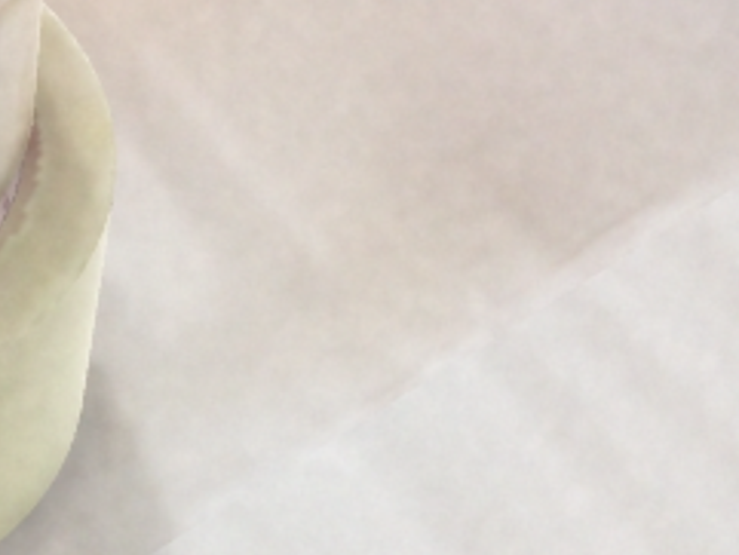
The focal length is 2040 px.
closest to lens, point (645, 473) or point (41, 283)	Point (41, 283)
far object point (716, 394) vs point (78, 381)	Point (716, 394)
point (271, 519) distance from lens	392 mm
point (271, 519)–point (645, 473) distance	78 mm
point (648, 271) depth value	444 mm
